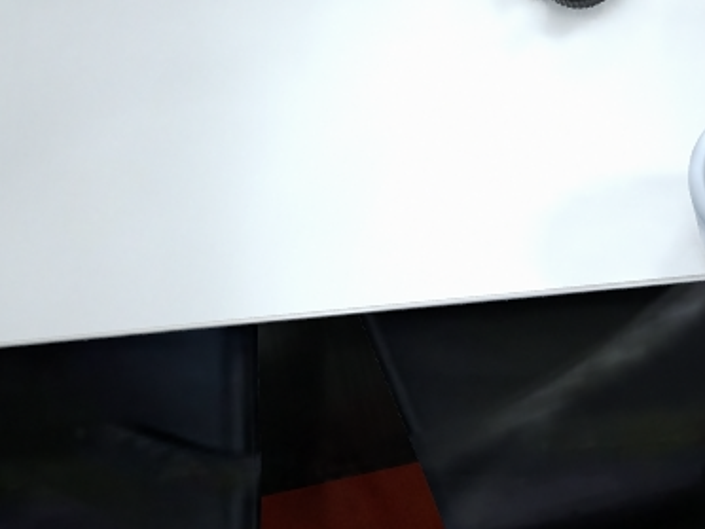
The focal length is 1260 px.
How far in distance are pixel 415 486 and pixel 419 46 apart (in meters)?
0.838

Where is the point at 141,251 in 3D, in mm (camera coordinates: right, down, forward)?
(-173, -11, 1047)

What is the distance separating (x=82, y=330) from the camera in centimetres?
105.4

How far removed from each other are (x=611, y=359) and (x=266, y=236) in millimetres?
373

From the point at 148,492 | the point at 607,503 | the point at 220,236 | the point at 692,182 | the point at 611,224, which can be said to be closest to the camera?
the point at 692,182

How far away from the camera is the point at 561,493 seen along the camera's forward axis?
3.881ft

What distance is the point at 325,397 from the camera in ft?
5.712

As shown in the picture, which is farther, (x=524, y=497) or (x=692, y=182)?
(x=524, y=497)

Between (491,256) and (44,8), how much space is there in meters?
0.454

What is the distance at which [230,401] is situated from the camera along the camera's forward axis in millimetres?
1283

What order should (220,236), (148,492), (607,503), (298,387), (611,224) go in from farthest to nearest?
(298,387)
(148,492)
(607,503)
(220,236)
(611,224)

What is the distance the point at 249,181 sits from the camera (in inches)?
40.36

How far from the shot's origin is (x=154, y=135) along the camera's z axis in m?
1.054

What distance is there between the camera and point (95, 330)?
3.447ft

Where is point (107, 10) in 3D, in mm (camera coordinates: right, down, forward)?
(-210, -218, 1080)

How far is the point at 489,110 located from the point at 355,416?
0.827 meters

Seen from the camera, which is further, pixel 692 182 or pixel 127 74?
pixel 127 74

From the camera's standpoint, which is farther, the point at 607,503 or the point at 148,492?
the point at 148,492

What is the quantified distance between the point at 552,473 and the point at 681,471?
0.392ft

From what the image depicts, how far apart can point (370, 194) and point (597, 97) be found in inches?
7.60

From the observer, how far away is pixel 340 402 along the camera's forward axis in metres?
1.734

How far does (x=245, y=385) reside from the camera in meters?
1.279

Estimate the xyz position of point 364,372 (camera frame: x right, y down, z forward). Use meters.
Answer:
(0.017, 0.147, 1.728)
